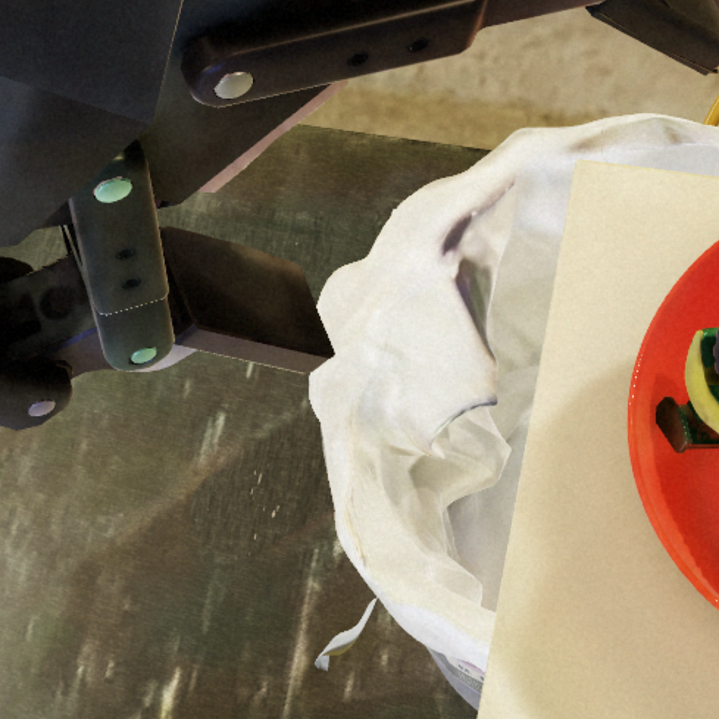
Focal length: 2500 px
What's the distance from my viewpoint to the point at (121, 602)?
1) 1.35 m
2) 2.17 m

1) 1.35 m

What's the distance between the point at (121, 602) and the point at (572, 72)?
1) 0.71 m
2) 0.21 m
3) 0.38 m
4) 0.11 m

1) 0.71 m

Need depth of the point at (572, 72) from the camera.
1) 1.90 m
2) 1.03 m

1) 1.90 m

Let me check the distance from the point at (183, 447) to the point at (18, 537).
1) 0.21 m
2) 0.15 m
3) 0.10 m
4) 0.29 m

3) 0.10 m

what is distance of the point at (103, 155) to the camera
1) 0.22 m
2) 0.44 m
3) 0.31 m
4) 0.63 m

3) 0.31 m

